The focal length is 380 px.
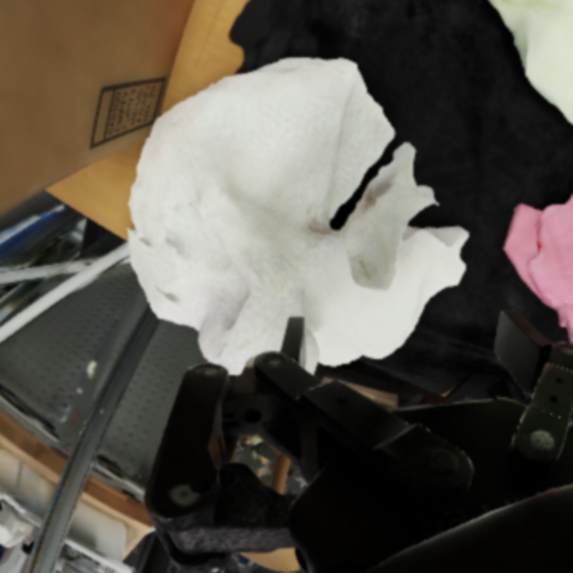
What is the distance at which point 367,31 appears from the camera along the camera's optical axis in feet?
0.65

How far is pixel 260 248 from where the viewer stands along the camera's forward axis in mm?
220

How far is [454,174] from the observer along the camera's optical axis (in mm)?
237

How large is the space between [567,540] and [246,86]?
0.24 m

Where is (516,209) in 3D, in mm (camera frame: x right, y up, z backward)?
(167, 54, -236)

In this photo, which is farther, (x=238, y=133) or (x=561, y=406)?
(x=238, y=133)

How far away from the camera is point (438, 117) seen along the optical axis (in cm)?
21.8

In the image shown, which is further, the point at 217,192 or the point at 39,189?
the point at 217,192

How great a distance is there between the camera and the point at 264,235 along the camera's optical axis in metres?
0.22

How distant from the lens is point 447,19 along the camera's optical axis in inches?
7.19

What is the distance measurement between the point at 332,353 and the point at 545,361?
0.22 m

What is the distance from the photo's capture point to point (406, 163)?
189 mm

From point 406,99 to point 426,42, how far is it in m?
0.04

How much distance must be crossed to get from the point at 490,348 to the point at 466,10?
0.28 meters

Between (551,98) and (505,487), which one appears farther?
(551,98)

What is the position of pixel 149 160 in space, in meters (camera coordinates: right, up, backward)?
(-0.104, 0.090, -0.258)

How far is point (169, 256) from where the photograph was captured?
26.4 cm
